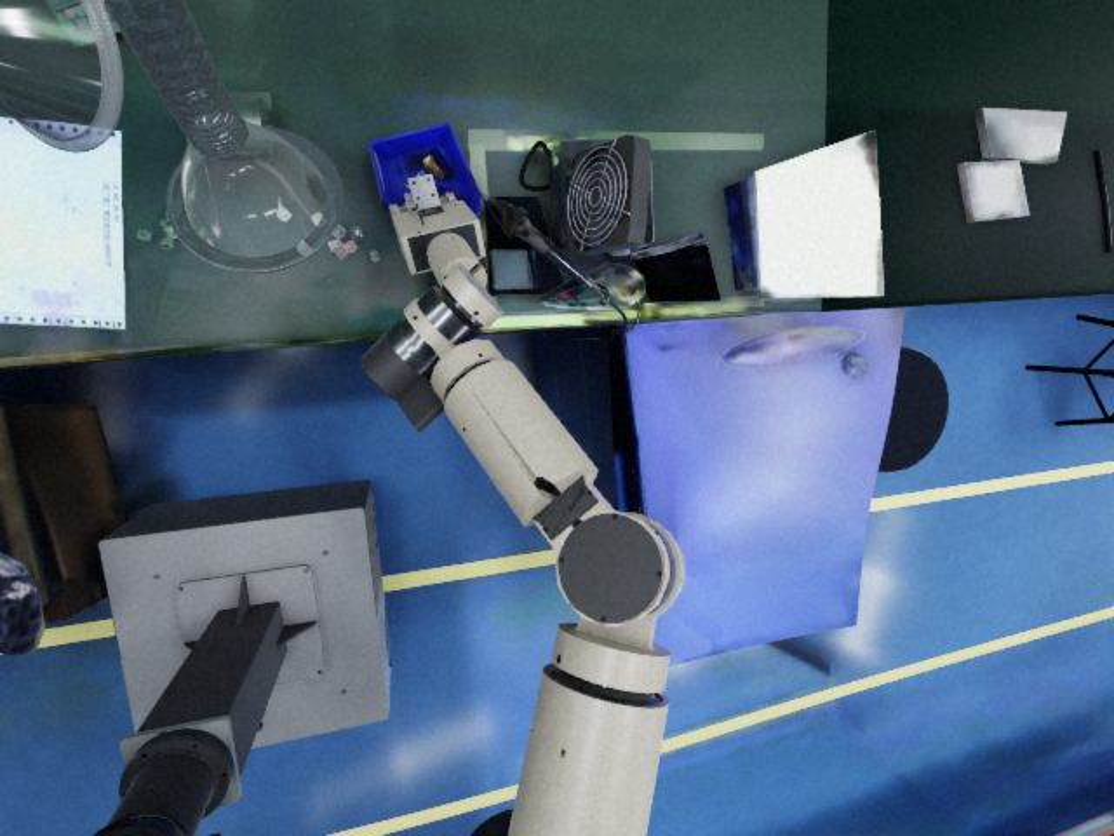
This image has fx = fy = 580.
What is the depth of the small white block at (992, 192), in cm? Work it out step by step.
Real size ≈ 9.6 cm
Endpoints: (989, 162), (996, 219)
Size in pixels = sqrt((996 - 989)^2 + (219 - 162)^2) = 57 px
Depth = focal length * real size / size in pixels = 580 * 9.6 / 57 = 97.7 cm
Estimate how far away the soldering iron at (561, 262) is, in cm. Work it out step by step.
Real size ≈ 15.5 cm
Endpoints: (517, 223), (607, 302)
Size in pixels = sqrt((607 - 517)^2 + (302 - 223)^2) = 120 px
Depth = focal length * real size / size in pixels = 580 * 15.5 / 120 = 74.9 cm
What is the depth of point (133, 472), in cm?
137.3
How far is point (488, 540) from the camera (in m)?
1.617
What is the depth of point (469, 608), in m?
1.633
